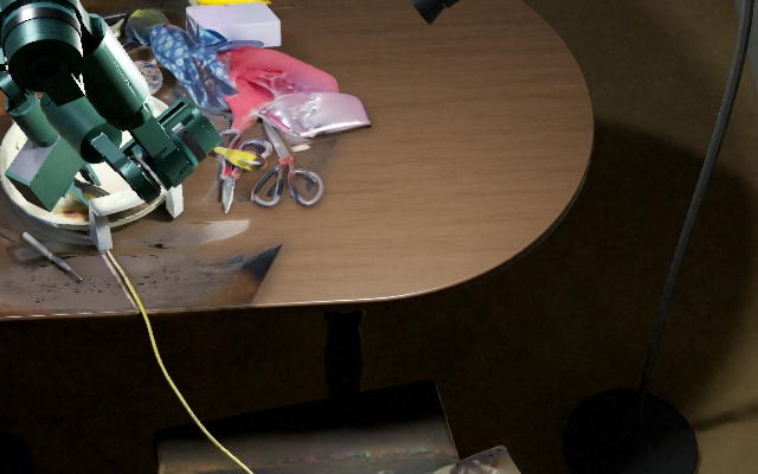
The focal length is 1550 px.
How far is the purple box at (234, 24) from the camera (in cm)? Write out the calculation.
Real size ≈ 15.5 cm
Endpoints: (187, 24), (280, 24)
Size in the image = 280 - 187 = 93 px
Distance from the camera = focal length · real size / size in the image = 1550 · 15.5 / 93 = 258.3 cm
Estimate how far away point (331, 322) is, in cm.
242.9
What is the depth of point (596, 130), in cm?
352.4
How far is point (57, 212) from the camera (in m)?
2.315
